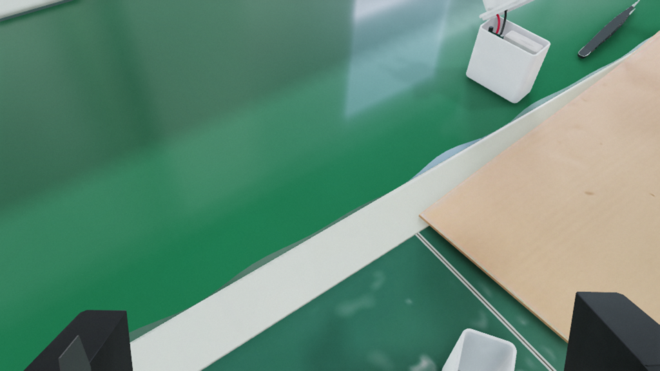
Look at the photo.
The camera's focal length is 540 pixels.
Give me the depth of the dark grey tweezers seen at (x=590, y=48). In mm, please. Answer: 559 mm
Identify whichever of the surface at (x=134, y=35) and the surface at (x=633, y=163) lies farther from the camera. Answer: the surface at (x=134, y=35)
How far is the dark grey tweezers seen at (x=590, y=48) from the surface at (x=134, y=35)? In mm, please. Answer: 471 mm
Could you estimate how far the surface at (x=140, y=160) is from the camera? In mm, please. Answer: 444 mm
How long would a straight line from the surface at (x=633, y=163) to the surface at (x=225, y=40) be? In mm, please. Answer: 397 mm
The surface at (x=271, y=62) vs the surface at (x=159, y=195): how much deeper into the scene is the first? In mm, please. Answer: 109 mm
Are the camera and the surface at (x=104, y=87) separated by more than 1000 mm? Reply YES or NO. Answer: NO
In three-dimensional space, how far apart are the surface at (x=140, y=160) and the surface at (x=159, y=195)? In mm, please. Answer: 42 mm
